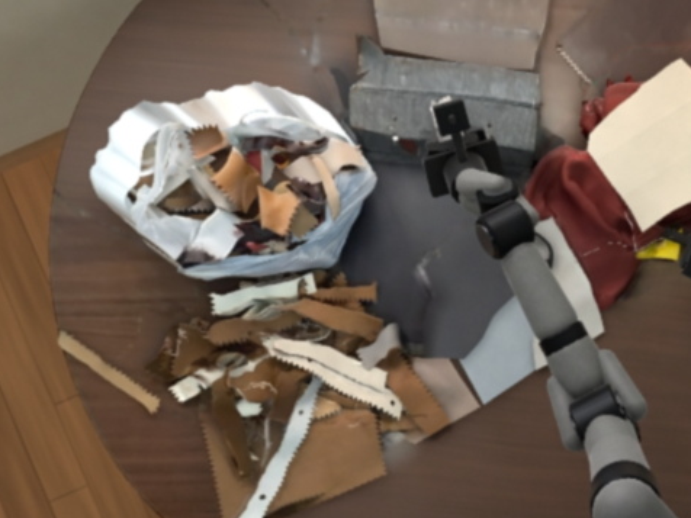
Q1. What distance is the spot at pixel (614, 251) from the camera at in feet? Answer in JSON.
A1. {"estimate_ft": 14.8}

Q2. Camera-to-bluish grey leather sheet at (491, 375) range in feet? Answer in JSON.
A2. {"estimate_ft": 14.8}

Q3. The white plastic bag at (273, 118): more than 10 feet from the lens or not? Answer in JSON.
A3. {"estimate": true}

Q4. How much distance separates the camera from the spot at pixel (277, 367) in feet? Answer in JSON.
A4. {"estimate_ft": 14.6}

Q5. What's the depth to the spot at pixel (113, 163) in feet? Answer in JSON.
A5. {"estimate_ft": 14.5}

